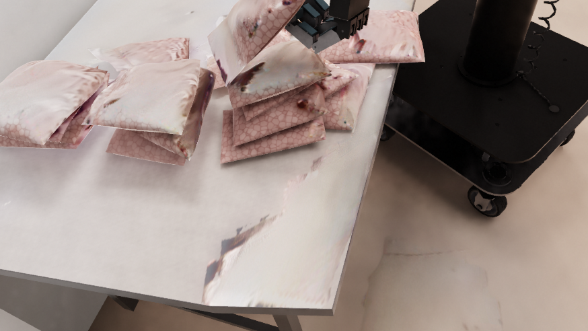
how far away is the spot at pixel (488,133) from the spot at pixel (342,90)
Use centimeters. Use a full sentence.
Between the spot at pixel (342,90) and the spot at pixel (488,133), the distance is 62 cm.

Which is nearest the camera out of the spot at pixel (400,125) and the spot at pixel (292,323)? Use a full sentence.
Comparing the spot at pixel (400,125) and the spot at pixel (292,323), the smaller distance from the camera belongs to the spot at pixel (292,323).

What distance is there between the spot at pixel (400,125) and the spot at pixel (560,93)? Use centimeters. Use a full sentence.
Taking depth into account, the spot at pixel (400,125) and the spot at pixel (560,93) are 50 cm apart.

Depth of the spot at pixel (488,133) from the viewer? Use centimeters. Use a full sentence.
The distance between the lens and the spot at pixel (488,133) is 138 cm.

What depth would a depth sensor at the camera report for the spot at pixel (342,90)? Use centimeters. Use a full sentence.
The camera is separated from the spot at pixel (342,90) by 98 cm.

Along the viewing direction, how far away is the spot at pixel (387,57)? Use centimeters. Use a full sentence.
From the lens, the spot at pixel (387,57) is about 103 cm away.

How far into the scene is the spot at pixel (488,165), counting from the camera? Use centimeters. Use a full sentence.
The estimated depth of the spot at pixel (488,165) from the camera is 151 cm.

